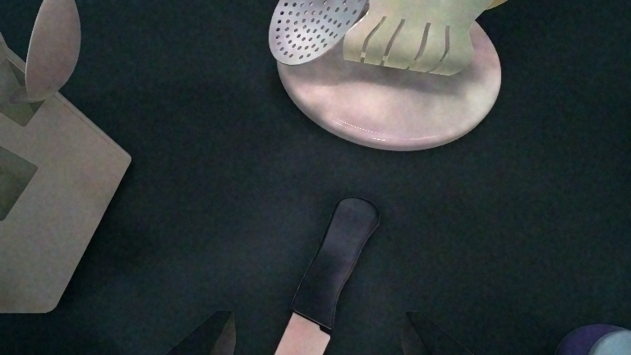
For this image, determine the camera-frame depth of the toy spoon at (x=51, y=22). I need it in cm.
5.5 cm
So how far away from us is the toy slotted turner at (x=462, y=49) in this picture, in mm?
112 mm
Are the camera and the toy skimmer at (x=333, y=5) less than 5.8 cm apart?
no
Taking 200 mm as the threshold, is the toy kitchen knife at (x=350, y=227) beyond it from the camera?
no
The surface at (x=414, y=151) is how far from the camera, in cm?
15.2 cm
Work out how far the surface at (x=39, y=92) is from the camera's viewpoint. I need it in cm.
6.5 cm
